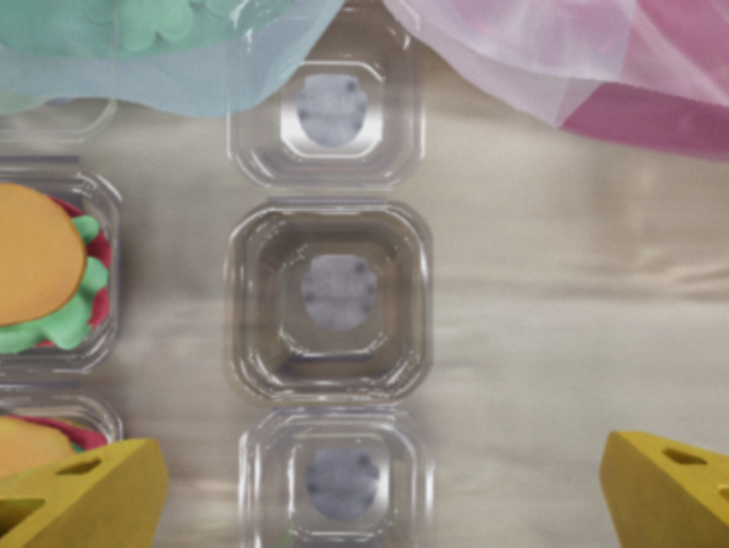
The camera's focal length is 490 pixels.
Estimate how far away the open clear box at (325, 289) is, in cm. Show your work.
Actual size ≈ 8.3 cm
Edges: (325, 195), (325, 407)
Apparent size = 407 − 195 = 212 px
Distance = focal length × actual size / apparent size = 490 × 8.3 / 212 = 19.2 cm
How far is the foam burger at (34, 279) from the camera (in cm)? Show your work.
Actual size ≈ 6.0 cm
Edges: (34, 190), (34, 345)
Apparent size = 345 − 190 = 155 px
Distance = focal length × actual size / apparent size = 490 × 6.0 / 155 = 19.0 cm
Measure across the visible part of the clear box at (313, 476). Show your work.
Actual size ≈ 7.9 cm
Edges: (233, 476), (432, 476)
Apparent size = 432 − 233 = 199 px
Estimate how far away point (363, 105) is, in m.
0.221
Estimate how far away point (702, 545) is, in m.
0.068
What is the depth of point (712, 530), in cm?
6.6
